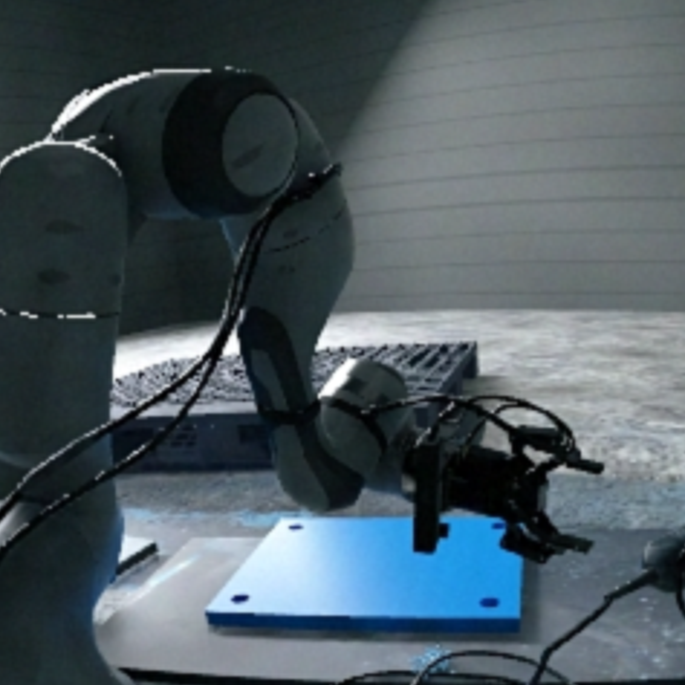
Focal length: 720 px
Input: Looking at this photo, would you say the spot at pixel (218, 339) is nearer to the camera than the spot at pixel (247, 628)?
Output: yes
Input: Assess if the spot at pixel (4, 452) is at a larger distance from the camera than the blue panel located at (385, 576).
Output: no
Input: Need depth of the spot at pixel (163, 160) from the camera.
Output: 438 mm
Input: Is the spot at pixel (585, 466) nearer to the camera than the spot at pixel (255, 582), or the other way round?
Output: the spot at pixel (585, 466)
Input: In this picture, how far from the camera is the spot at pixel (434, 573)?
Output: 1034 mm
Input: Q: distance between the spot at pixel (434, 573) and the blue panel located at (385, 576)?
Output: 76 mm
